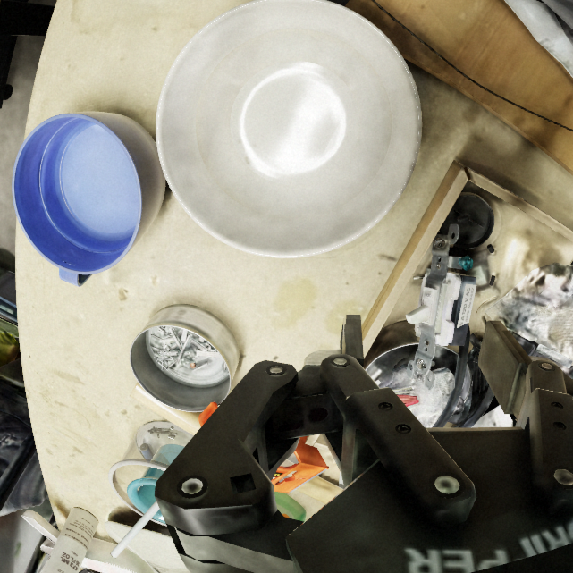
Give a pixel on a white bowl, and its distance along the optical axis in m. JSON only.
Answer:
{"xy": [308, 149], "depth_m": 0.250}

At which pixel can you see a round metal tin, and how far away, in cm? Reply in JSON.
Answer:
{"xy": [163, 383], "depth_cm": 34.2}

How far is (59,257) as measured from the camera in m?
0.267

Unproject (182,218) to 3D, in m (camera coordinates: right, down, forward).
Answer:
(-0.075, -0.049, 0.287)

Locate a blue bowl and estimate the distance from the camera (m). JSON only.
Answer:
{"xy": [103, 205], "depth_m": 0.286}

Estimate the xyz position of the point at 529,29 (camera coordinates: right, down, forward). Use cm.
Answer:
(12.8, -15.3, 17.3)

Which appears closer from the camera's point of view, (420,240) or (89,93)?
(420,240)

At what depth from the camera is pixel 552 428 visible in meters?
0.074

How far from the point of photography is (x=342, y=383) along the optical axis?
4.16 inches

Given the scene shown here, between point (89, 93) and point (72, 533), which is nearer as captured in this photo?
point (89, 93)

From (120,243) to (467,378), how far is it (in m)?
0.279

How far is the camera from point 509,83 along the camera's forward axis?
0.640 ft

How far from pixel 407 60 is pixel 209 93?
12.0 cm

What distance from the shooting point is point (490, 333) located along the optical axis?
146 mm

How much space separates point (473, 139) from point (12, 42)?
1444mm

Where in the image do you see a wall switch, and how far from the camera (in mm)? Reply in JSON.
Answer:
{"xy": [453, 306], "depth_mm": 238}

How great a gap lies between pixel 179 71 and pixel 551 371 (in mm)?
222

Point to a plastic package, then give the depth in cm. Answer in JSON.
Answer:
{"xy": [563, 12], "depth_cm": 15.4}

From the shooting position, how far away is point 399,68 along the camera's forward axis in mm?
182

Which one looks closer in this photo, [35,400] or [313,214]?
[313,214]

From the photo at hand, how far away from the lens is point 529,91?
19.4cm

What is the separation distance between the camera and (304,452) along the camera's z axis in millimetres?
313
